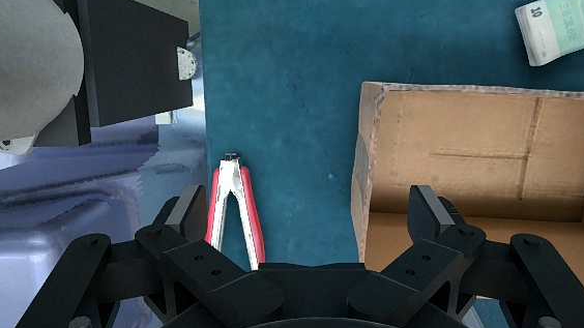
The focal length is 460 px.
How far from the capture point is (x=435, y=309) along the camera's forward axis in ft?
0.373

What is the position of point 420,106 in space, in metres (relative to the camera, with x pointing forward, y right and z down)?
(0.429, 0.121, -0.054)

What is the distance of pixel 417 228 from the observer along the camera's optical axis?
0.585ft

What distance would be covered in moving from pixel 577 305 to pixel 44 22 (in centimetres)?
42.9

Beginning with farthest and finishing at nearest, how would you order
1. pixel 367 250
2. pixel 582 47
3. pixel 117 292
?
pixel 582 47, pixel 367 250, pixel 117 292

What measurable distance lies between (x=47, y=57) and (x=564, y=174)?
47.8cm

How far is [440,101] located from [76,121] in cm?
34.5

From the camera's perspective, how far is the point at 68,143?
0.444 m

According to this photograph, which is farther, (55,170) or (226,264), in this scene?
(55,170)

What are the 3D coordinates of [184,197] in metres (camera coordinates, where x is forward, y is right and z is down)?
(0.176, -0.041, 0.013)

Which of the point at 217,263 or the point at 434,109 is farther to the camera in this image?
the point at 434,109

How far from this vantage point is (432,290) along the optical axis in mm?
116

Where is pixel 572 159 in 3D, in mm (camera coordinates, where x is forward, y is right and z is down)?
(428, 263, -4)

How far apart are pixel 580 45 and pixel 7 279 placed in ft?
1.919

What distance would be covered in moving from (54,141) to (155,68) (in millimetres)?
209

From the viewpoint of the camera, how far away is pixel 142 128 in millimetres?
824

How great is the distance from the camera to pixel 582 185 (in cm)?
43.2

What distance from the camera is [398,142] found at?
1.432 ft

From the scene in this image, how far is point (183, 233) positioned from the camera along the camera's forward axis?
0.157 m

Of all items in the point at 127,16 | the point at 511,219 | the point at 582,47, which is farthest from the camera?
the point at 127,16

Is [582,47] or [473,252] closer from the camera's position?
[473,252]

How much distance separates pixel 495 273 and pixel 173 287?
3.84 inches

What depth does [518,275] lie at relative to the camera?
14.0cm
